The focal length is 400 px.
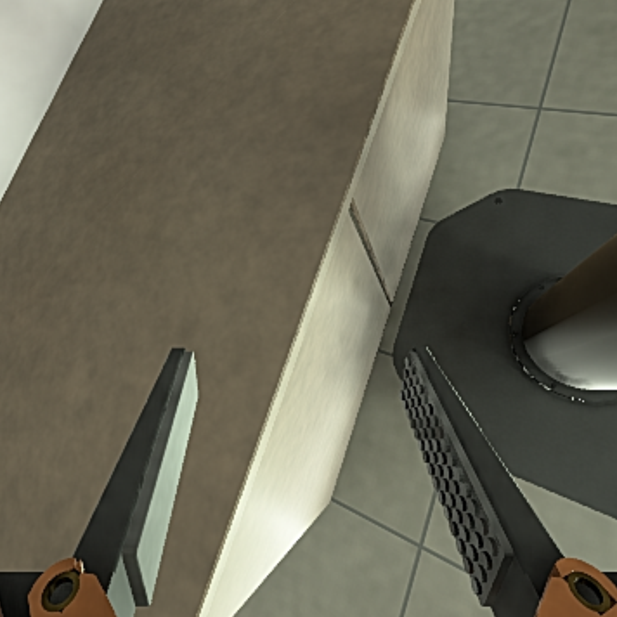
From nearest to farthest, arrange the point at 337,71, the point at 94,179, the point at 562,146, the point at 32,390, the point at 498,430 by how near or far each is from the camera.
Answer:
the point at 337,71, the point at 32,390, the point at 94,179, the point at 498,430, the point at 562,146

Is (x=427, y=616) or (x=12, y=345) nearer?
(x=12, y=345)

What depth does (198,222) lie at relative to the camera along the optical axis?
436 mm

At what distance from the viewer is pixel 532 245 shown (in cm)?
72.3

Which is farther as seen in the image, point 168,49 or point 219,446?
point 168,49

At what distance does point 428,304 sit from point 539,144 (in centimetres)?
73.2

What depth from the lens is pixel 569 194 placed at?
1.098 m

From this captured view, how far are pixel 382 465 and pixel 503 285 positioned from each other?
59.9 centimetres

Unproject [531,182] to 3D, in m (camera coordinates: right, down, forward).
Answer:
(0.603, -0.352, 1.127)

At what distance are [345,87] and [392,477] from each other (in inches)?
37.70

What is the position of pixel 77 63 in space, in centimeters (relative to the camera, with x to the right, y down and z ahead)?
(-35.5, -37.6, 54.7)

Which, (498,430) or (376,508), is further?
(376,508)

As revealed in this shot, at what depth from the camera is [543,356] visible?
24.46 inches

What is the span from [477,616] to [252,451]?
0.926 m

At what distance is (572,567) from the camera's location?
0.272 ft

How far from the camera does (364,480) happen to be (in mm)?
1113

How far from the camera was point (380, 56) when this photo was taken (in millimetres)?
413

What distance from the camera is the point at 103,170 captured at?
490 mm

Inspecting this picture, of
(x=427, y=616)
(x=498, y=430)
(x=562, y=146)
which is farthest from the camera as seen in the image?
(x=562, y=146)

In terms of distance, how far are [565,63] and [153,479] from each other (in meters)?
1.514

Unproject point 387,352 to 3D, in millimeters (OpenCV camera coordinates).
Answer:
(208, 111, 1150)

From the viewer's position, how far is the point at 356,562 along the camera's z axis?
1.088m

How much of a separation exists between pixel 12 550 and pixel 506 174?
4.216ft
